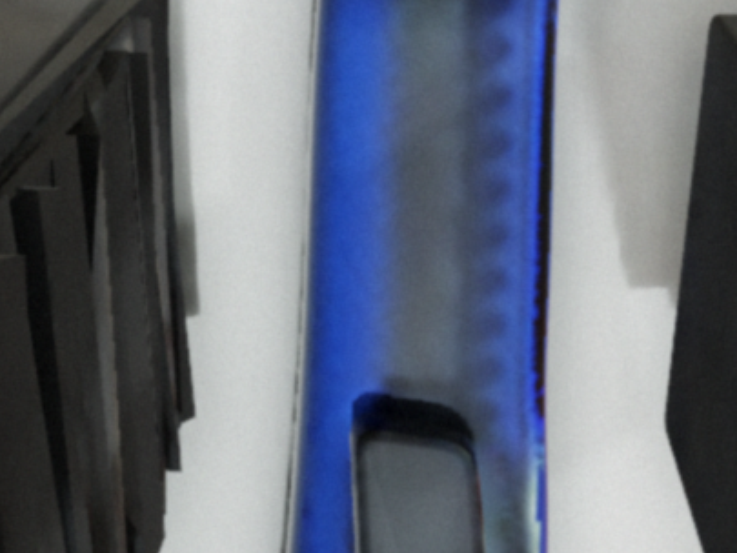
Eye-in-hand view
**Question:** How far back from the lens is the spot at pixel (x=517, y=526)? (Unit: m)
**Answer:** 0.087 metres

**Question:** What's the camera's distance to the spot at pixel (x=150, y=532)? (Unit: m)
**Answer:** 0.072 metres

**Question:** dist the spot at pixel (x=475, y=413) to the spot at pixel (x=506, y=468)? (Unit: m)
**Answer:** 0.004 metres

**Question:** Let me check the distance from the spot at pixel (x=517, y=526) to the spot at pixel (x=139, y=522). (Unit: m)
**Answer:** 0.027 metres

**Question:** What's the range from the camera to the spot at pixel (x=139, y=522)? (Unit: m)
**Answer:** 0.071 metres

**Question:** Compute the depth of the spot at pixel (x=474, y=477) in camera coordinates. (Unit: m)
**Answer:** 0.084 metres

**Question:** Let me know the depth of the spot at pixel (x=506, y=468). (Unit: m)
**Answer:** 0.086 metres

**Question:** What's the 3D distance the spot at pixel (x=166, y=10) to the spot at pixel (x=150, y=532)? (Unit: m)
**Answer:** 0.029 metres

